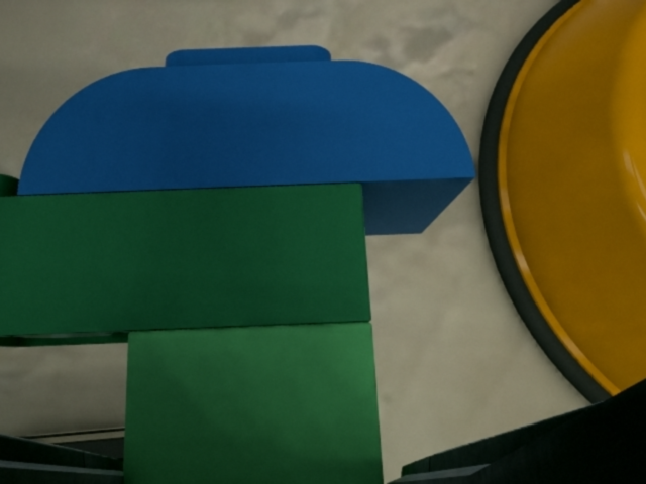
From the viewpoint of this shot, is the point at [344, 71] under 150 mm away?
Yes.

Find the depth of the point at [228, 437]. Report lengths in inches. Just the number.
2.4

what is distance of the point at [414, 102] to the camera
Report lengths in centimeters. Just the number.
7.4

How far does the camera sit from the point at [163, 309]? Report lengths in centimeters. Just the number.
6.5

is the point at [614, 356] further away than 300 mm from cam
No.

